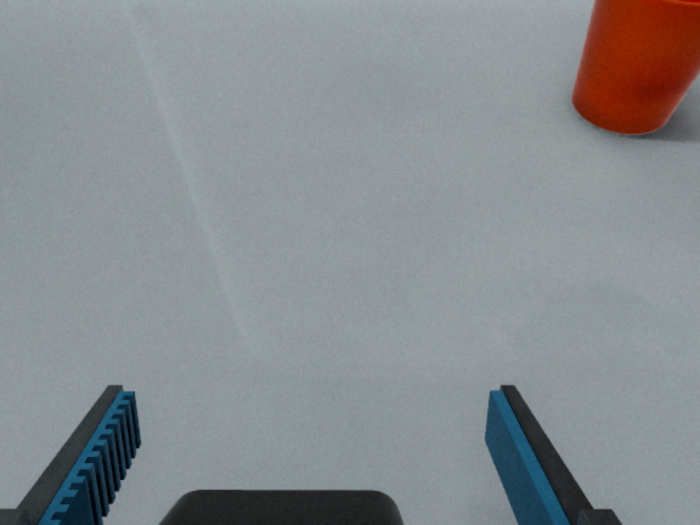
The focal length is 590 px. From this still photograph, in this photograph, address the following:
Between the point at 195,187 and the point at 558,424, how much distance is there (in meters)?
0.199

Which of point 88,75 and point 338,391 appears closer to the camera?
point 338,391

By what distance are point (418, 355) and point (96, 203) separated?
0.174 m

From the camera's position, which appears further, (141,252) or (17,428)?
(141,252)

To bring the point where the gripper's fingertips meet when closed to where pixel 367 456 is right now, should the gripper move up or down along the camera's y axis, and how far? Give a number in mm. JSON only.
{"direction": "down", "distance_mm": 29}

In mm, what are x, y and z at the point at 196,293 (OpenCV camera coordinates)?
(-67, 13, 256)

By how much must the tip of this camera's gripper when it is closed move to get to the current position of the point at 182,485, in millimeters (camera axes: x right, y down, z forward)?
(-48, 37, 48)

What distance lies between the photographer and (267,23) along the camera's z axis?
40.6cm

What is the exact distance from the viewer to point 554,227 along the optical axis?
0.941 ft

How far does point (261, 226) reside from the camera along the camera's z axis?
28.3 cm

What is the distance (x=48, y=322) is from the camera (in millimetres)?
244

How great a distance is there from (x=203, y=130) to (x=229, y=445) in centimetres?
18.6

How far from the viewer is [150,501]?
0.653 ft

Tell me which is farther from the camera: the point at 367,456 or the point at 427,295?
the point at 427,295

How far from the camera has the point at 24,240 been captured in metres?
0.273

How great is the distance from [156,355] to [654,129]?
0.935ft

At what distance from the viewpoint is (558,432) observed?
0.721 feet

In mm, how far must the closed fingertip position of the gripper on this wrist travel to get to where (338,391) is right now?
73

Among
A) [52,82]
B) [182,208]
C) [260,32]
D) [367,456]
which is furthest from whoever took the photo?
[260,32]

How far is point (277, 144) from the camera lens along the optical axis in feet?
1.059

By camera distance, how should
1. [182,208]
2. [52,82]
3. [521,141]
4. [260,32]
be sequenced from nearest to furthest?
[182,208] < [521,141] < [52,82] < [260,32]

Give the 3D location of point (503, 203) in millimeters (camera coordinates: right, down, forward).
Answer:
(76, -29, 297)

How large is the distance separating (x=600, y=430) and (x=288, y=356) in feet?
0.393

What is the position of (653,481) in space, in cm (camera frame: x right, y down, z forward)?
(10.5, 7.6, 20.9)

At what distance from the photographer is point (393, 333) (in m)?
0.245

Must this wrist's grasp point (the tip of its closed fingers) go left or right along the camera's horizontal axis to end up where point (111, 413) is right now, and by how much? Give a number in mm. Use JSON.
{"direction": "left", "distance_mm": 47}

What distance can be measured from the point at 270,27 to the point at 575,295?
0.891 feet
